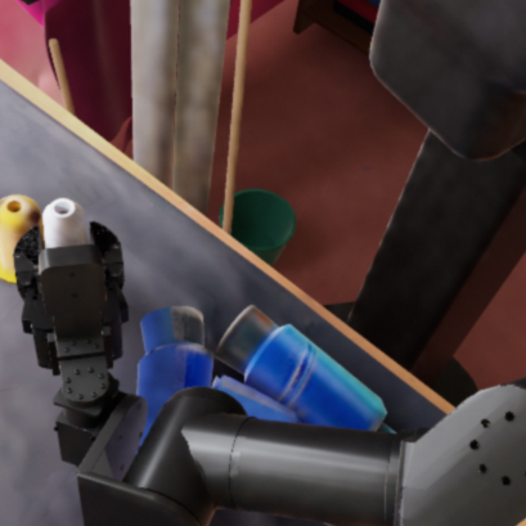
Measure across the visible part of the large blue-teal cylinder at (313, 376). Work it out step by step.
Physical size ~ 7.0 cm
Opposite edges: (288, 408), (330, 357)
Size in the image = sqrt((330 - 288)**2 + (408 - 357)**2) = 66 px
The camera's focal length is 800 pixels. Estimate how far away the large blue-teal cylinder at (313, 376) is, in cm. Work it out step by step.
Depth = focal length * physical size / size in the image = 800 * 7.0 / 66 = 84.8 cm
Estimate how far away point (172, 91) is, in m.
1.643
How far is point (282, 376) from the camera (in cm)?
82.0
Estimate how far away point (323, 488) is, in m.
0.567
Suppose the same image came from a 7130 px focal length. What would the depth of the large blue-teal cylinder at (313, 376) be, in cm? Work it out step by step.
Depth = focal length * physical size / size in the image = 7130 * 7.0 / 66 = 756.2 cm
